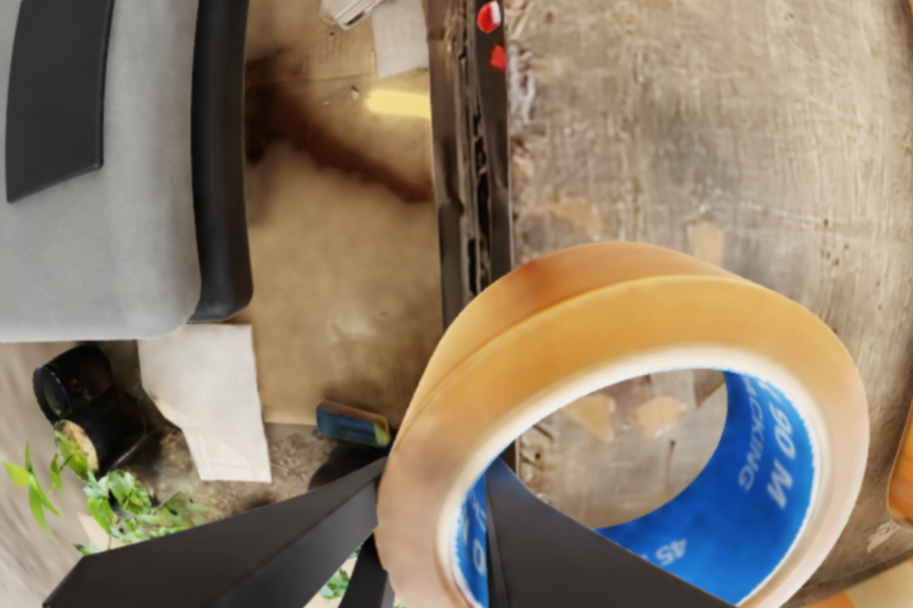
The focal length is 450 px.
> to reach the small card at 389,31 do the jaws go right? Reply YES or NO.
NO
> To have my jaws aim straight at the small card at 389,31, which way in my camera view: up or down?
To aim directly at the small card at 389,31, the end effector must shift, in its own camera frame, up.
